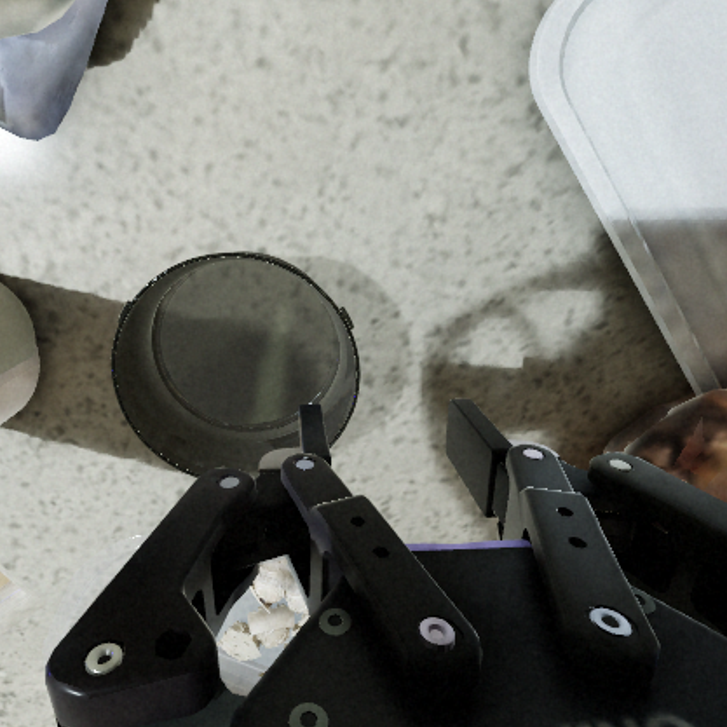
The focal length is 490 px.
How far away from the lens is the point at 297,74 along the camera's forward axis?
0.707 ft

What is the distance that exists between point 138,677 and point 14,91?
22.8 centimetres

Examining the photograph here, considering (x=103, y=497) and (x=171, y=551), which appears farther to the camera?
(x=103, y=497)

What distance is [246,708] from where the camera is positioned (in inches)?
2.63

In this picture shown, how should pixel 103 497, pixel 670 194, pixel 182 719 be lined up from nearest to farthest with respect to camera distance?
1. pixel 182 719
2. pixel 670 194
3. pixel 103 497

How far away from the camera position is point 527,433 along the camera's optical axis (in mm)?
293

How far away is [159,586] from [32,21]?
0.203 meters

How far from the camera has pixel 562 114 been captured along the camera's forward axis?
0.717ft

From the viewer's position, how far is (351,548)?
87mm

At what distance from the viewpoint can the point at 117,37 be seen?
0.657ft

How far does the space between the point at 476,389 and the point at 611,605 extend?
0.666 ft

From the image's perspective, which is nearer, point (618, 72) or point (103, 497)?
point (618, 72)

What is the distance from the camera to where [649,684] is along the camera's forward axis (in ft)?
0.248

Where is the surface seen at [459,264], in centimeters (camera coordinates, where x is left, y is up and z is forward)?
(-4.6, 5.1, 25.5)

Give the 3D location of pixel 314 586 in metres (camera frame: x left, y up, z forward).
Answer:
(0.011, -0.047, 0.105)

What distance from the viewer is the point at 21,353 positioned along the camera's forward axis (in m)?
0.219

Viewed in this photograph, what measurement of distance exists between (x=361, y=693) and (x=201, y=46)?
242mm
